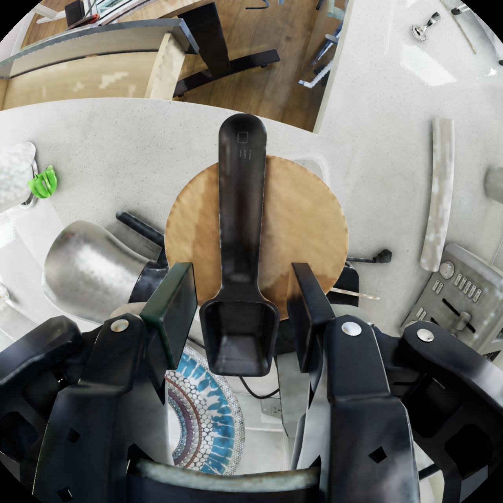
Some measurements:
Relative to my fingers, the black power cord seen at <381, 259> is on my right.
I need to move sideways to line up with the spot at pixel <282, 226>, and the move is twenty-two millimetres to the right.
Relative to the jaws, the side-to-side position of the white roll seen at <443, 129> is three hundred twenty millimetres to the right.
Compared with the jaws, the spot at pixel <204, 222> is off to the left.
